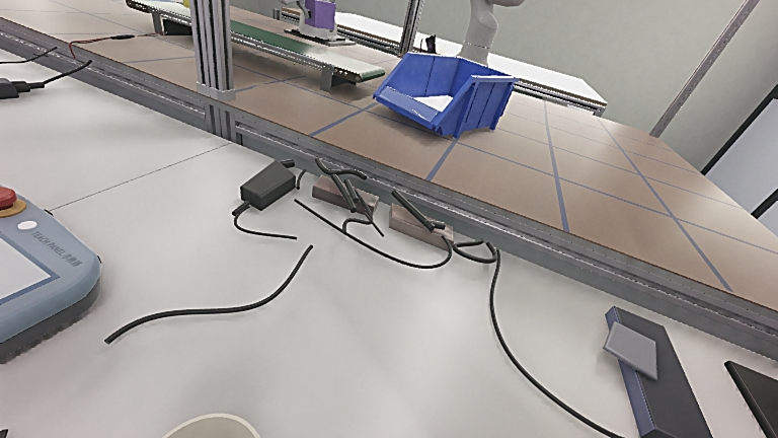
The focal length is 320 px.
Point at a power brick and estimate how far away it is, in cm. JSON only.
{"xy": [257, 191], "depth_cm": 49.7}
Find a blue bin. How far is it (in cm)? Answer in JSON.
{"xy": [483, 108], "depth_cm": 81.3}
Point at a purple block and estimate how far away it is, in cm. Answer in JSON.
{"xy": [323, 16], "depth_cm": 82.8}
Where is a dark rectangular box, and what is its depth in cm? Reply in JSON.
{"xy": [653, 375], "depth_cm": 36.8}
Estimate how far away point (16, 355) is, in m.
0.276
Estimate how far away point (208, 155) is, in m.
0.606
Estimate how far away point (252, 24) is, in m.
1.448
